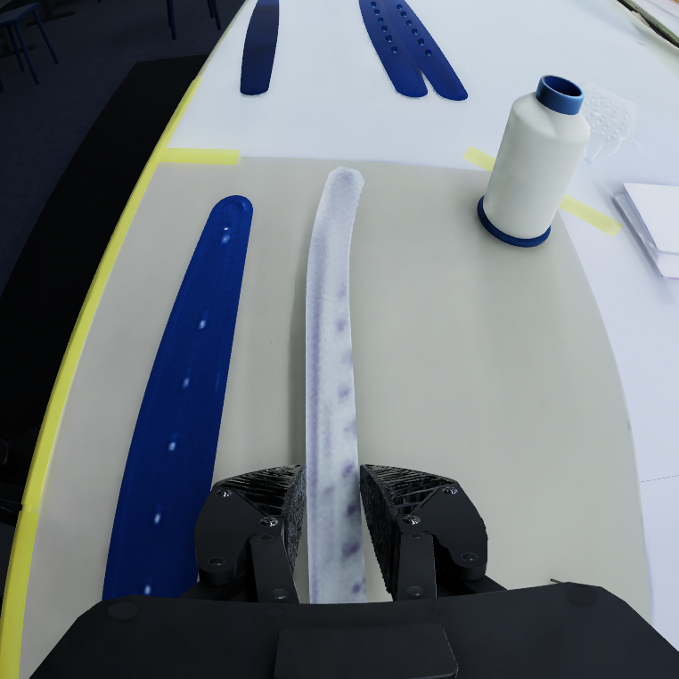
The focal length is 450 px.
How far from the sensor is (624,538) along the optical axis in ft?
0.636

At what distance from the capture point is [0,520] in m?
0.445

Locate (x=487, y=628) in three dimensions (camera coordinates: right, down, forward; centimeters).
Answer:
(2.0, 4.0, 5.2)

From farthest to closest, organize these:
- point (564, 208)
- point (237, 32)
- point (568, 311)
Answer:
1. point (237, 32)
2. point (564, 208)
3. point (568, 311)

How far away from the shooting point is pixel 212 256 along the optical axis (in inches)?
10.91

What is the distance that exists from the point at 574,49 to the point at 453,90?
32.3cm

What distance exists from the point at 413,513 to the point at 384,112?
363 millimetres

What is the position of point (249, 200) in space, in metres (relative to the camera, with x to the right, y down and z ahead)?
(-0.064, -0.098, 0.306)

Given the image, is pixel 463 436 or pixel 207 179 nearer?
pixel 463 436

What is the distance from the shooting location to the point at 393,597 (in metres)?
0.115

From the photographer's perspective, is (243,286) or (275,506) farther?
(243,286)

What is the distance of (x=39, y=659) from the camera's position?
5.89 inches

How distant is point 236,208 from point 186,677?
0.295 meters

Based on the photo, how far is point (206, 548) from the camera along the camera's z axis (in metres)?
0.098

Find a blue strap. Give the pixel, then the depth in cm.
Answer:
[187, 388], 23.0 cm

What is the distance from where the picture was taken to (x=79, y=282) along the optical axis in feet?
3.906

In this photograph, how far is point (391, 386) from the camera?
239 millimetres

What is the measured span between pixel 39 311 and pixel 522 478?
1344 millimetres

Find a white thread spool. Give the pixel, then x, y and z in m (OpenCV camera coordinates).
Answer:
(519, 172), at (0.112, -0.100, 0.249)
